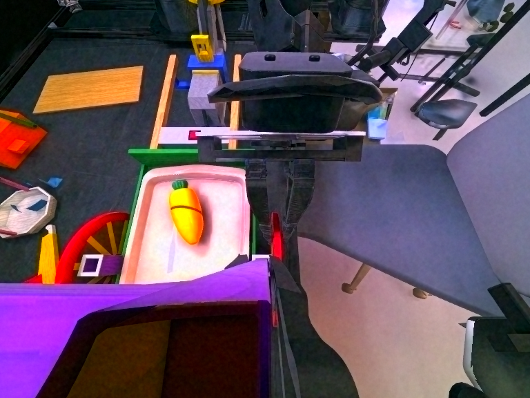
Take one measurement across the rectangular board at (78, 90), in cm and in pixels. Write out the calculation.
Real span ~ 25.3 cm
Edges: (40, 95), (141, 83)
Span in the image = sqrt((141 - 40)**2 + (95 - 83)**2) = 102 px
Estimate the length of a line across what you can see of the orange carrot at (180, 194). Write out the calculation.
Real span ~ 3.2 cm
Edges: (170, 193), (197, 198)
Span in the image = sqrt((197 - 170)**2 + (198 - 193)**2) = 27 px
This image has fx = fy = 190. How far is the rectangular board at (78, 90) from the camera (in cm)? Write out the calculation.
Depth = focal length * real span / span in the image = 190 * 25.3 / 102 = 47.1 cm
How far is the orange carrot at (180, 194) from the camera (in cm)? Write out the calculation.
Depth = focal length * real span / span in the image = 190 * 3.2 / 27 = 22.5 cm
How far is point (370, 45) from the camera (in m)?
0.148
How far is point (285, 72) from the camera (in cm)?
7.1
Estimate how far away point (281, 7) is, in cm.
13.2
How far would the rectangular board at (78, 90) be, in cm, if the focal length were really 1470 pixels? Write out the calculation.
Depth = focal length * real span / span in the image = 1470 * 25.3 / 102 = 364.6 cm
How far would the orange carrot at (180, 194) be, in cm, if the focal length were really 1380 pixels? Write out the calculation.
Depth = focal length * real span / span in the image = 1380 * 3.2 / 27 = 163.6 cm
